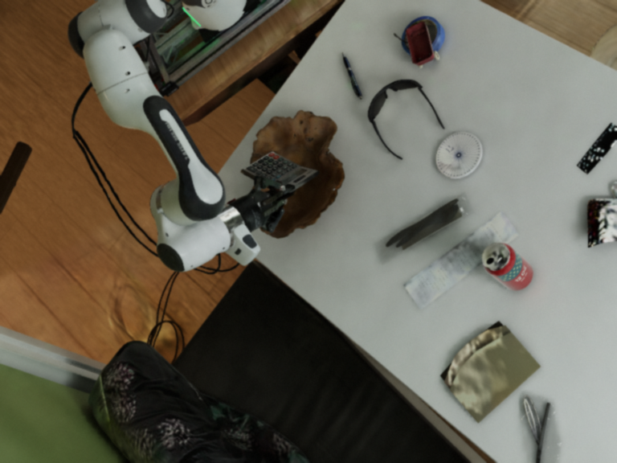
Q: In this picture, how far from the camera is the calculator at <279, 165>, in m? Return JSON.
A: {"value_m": 2.58}
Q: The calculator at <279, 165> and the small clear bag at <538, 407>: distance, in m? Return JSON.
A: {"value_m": 0.80}
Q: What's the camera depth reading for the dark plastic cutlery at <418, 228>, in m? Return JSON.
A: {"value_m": 2.42}
